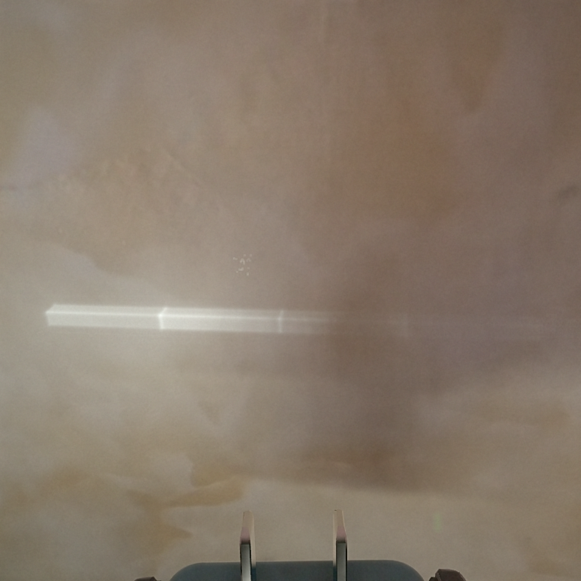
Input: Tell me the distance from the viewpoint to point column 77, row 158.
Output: Approximately 107 millimetres
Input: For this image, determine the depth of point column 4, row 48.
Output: Approximately 100 millimetres
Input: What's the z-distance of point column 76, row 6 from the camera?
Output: Approximately 95 millimetres
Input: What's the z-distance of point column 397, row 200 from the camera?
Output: Approximately 103 millimetres
